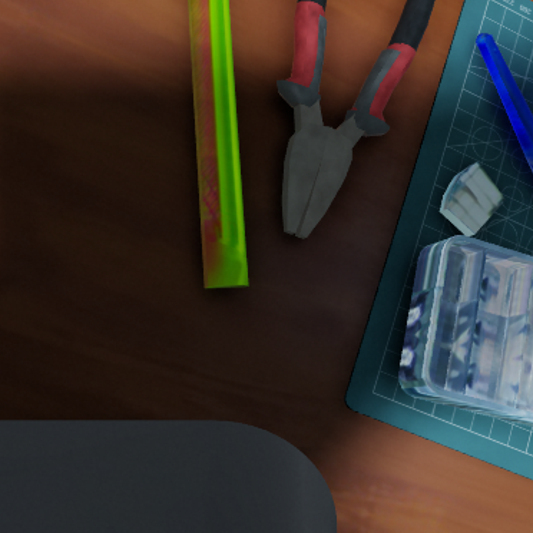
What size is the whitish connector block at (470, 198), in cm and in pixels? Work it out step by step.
Real size: about 2.8 cm
Edges: (449, 220), (490, 179)
Size in the image = sqrt((490 - 449)^2 + (220 - 179)^2) = 58 px
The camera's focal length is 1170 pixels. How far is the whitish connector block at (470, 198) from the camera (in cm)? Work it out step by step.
Distance from the camera = focal length * real size / size in the image = 1170 * 2.8 / 58 = 56.5 cm
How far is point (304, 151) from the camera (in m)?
0.499
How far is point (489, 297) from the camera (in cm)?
52.8
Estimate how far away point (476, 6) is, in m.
0.559
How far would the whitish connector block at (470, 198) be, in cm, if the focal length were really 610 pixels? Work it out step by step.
Distance from the camera = focal length * real size / size in the image = 610 * 2.8 / 58 = 29.4 cm
